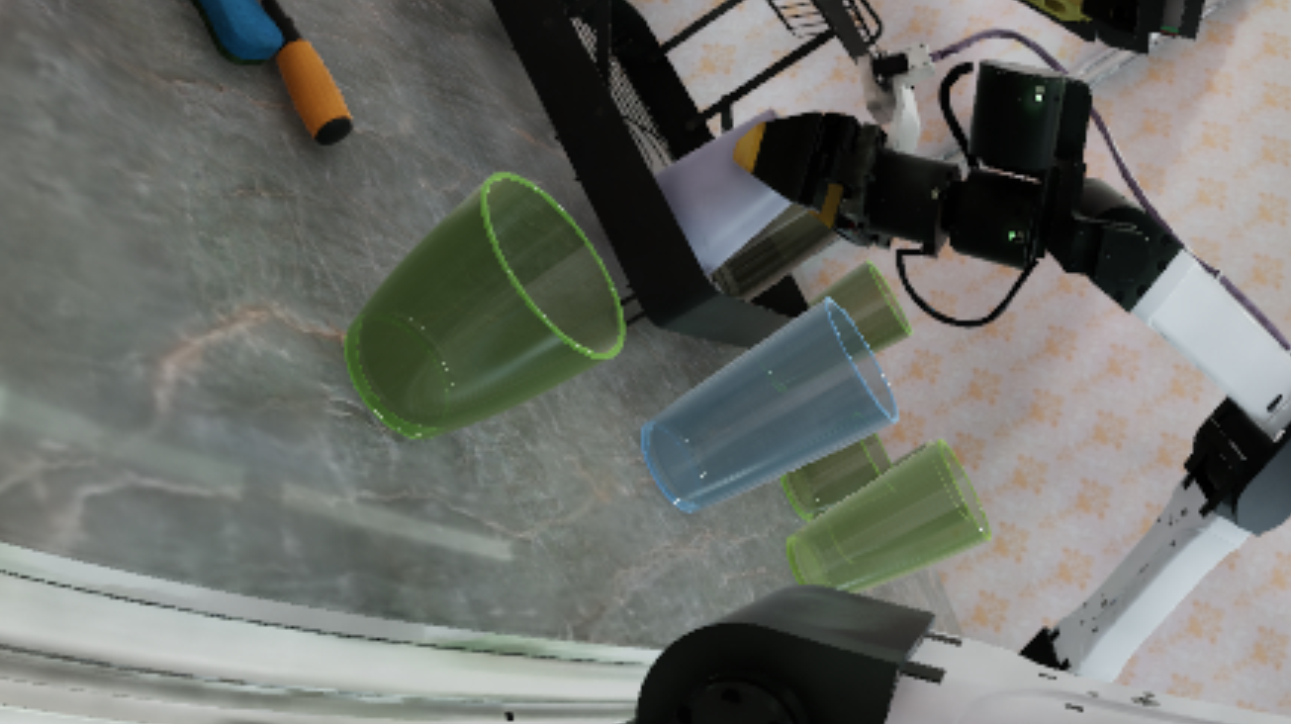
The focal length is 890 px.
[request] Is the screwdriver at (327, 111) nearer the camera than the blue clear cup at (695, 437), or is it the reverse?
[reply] It looks like the screwdriver is nearer.
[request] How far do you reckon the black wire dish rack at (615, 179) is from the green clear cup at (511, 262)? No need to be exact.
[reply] The distance is about 0.24 m.
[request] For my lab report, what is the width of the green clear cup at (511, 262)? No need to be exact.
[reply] 0.08 m wide.
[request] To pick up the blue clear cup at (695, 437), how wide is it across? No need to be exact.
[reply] Around 0.07 m, I'd say.
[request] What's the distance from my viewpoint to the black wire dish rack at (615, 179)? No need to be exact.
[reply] Approximately 0.60 m.
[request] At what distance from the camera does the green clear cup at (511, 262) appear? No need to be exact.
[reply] Looks like 0.38 m.
